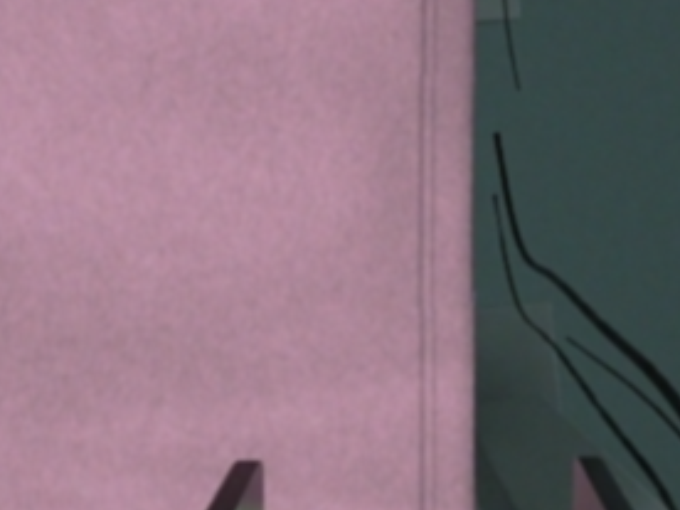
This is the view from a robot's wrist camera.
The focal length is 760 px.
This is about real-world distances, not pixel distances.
> What is the distance between pixel (457,242) and pixel (388,89), measured point to point?
5.9 centimetres
> is pixel (388,89) further away than 40 centimetres from cam
No
> What's the depth of pixel (429,190) in this frame?
26.1 centimetres
